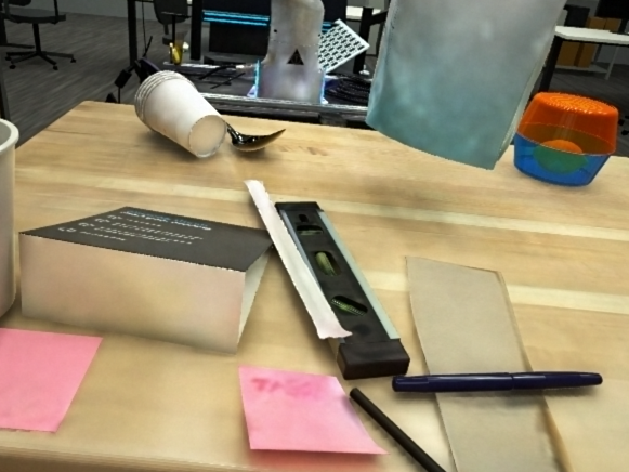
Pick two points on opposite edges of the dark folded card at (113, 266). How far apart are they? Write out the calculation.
Real size ≈ 16.7 cm
Edges: (19, 249), (256, 293)
Size in pixels = √((256 - 19)² + (293 - 249)²) = 241 px
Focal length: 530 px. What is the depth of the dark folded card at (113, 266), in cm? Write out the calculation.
Depth = focal length · real size / size in pixels = 530 · 16.7 / 241 = 36.7 cm
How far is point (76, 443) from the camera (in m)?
0.275
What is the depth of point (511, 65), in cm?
46.7
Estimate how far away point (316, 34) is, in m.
1.113
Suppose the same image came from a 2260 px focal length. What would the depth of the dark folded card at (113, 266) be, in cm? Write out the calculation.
Depth = focal length · real size / size in pixels = 2260 · 16.7 / 241 = 156.6 cm
